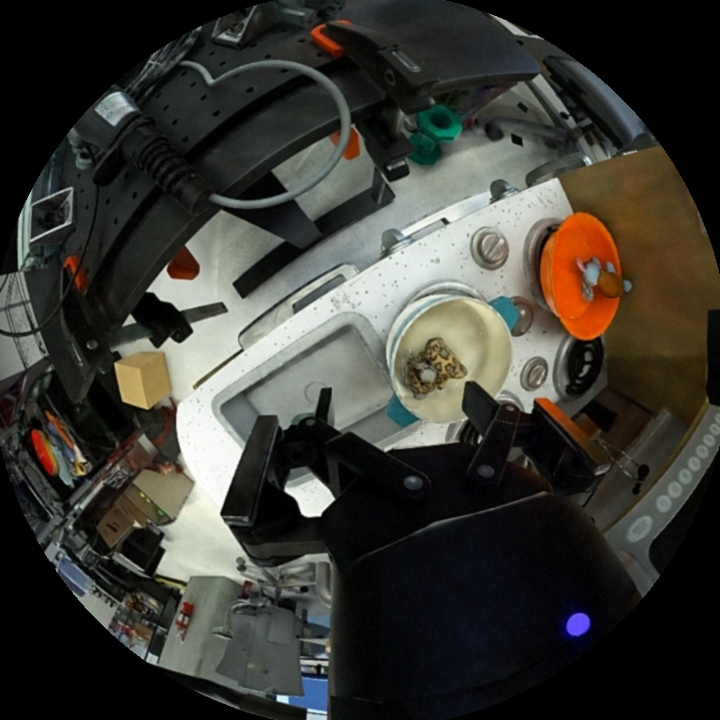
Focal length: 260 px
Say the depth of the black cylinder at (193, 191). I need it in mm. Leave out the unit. 91
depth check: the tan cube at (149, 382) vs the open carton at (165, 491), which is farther open carton
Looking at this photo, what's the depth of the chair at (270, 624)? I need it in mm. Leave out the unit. 853
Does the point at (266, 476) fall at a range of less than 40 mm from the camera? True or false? false
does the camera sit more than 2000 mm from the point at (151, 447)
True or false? false
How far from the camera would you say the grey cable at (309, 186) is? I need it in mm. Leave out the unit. 107
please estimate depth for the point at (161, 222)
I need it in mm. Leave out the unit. 117
